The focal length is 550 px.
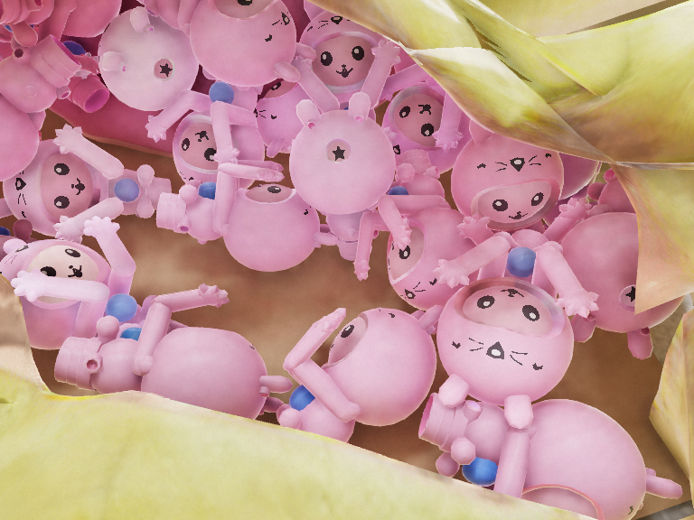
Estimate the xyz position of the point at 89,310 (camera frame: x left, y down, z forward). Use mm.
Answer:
(124, 24, 264)

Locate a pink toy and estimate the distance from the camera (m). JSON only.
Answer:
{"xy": [280, 233], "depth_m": 0.302}

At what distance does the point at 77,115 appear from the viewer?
0.384 meters

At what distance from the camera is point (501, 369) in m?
0.225

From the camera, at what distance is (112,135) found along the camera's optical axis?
0.402 m

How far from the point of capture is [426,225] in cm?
28.7

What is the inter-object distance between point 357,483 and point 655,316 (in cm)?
15.8

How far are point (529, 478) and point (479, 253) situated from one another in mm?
95

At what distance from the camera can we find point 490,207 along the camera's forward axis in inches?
11.35

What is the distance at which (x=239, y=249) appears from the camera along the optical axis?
308mm

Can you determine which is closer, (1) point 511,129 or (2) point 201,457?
(1) point 511,129

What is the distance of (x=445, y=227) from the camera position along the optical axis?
284 mm

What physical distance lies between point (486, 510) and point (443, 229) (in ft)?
0.472

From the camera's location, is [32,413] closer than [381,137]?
Yes

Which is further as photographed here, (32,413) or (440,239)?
(440,239)

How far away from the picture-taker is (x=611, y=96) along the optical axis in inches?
6.58

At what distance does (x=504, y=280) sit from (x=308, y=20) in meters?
0.221

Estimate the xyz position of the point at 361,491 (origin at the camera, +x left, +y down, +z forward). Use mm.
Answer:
(-5, 79, 186)
